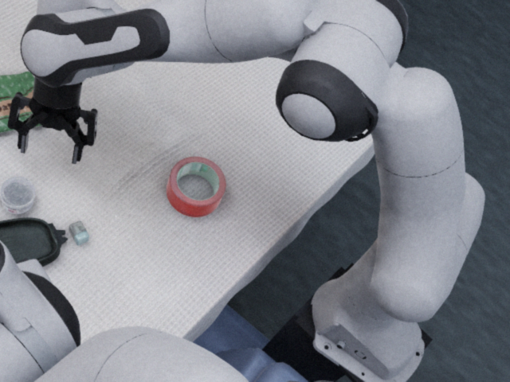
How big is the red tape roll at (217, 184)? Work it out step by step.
Actual span ≈ 11.4 cm
Edges: (186, 215), (205, 158)
Apparent span = √((205 − 186)² + (215 − 158)²) = 60 px
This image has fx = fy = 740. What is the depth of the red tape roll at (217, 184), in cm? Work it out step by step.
Depth = focal length × actual span ÷ apparent span = 740 × 11.4 ÷ 60 = 140.6 cm
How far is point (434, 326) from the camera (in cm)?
222.2
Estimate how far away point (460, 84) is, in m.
2.72
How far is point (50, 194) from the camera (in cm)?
133.0
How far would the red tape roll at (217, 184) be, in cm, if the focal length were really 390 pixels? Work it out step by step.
Depth = focal length × actual span ÷ apparent span = 390 × 11.4 ÷ 60 = 74.1 cm
